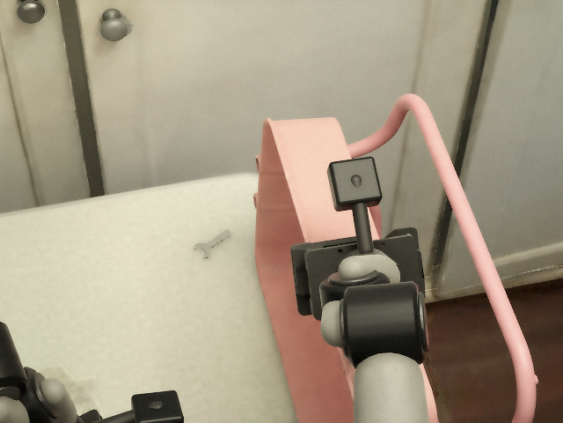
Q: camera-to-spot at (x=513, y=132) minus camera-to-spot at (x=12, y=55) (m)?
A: 0.31m
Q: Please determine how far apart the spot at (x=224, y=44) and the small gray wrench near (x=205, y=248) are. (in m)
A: 0.26m
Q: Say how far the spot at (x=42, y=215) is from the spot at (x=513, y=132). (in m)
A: 0.72m
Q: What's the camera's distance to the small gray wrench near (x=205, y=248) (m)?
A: 1.47m
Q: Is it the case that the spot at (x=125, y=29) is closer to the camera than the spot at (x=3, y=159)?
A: Yes
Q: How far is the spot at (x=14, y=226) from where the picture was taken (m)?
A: 1.48m
